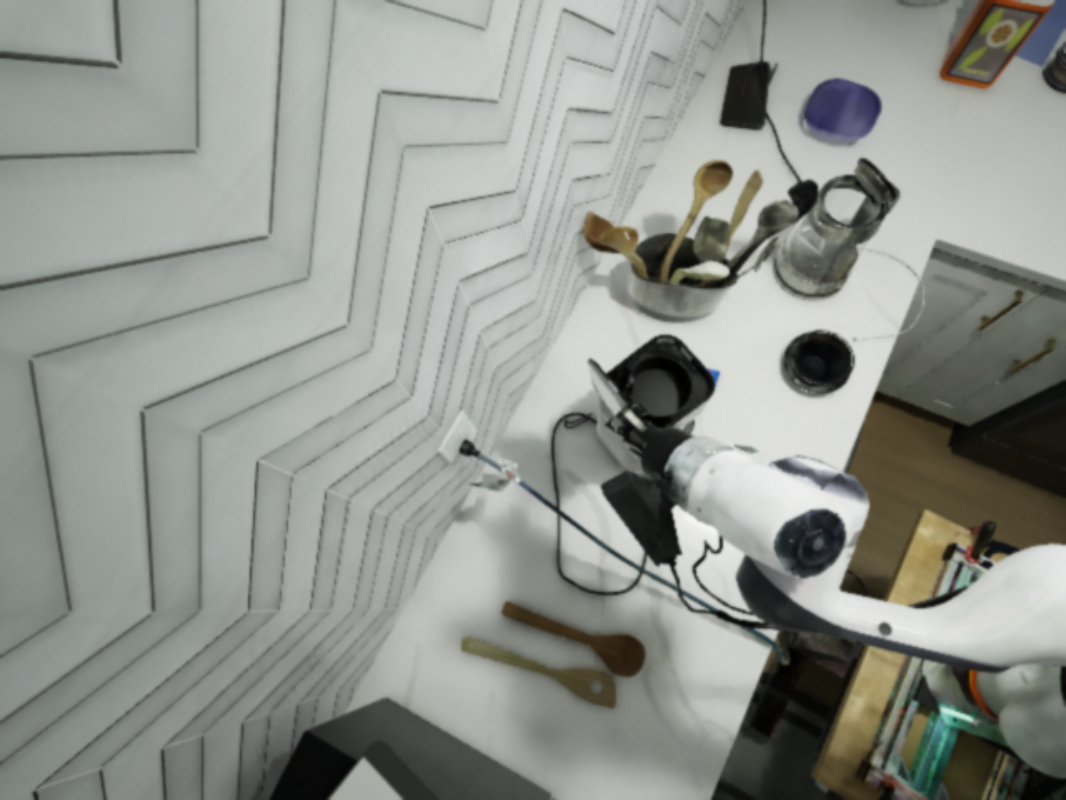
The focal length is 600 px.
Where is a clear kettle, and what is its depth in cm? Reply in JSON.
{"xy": [821, 244], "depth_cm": 113.6}
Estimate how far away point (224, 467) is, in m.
0.507
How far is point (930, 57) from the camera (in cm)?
146.8
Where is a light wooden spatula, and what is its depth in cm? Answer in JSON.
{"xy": [575, 680], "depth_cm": 109.1}
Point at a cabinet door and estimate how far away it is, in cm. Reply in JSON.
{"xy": [1038, 334], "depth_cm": 144.8}
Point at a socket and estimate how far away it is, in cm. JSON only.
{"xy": [463, 430], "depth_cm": 100.2}
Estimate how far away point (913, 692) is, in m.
1.173
